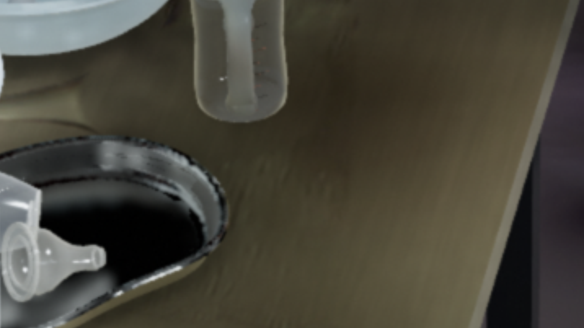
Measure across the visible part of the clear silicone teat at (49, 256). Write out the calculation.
Physical span: about 2.8 cm
Endpoints: (36, 226), (60, 282)
Apparent span = sqrt((60 - 36)^2 + (282 - 226)^2) = 61 px
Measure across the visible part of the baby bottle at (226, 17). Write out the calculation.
Physical span: about 4.5 cm
Endpoints: (192, 17), (283, 17)
Apparent span = 283 - 192 = 91 px
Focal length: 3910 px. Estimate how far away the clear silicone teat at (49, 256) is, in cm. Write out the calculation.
Depth = focal length * physical span / apparent span = 3910 * 2.8 / 61 = 179.5 cm
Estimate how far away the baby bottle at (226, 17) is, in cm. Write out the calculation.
Depth = focal length * physical span / apparent span = 3910 * 4.5 / 91 = 193.4 cm
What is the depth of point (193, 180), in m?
1.905
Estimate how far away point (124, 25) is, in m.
1.999
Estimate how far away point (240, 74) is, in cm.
191.2
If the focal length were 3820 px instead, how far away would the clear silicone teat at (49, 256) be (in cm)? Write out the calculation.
Depth = focal length * physical span / apparent span = 3820 * 2.8 / 61 = 175.3 cm
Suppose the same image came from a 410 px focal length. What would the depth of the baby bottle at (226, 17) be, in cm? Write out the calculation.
Depth = focal length * physical span / apparent span = 410 * 4.5 / 91 = 20.3 cm
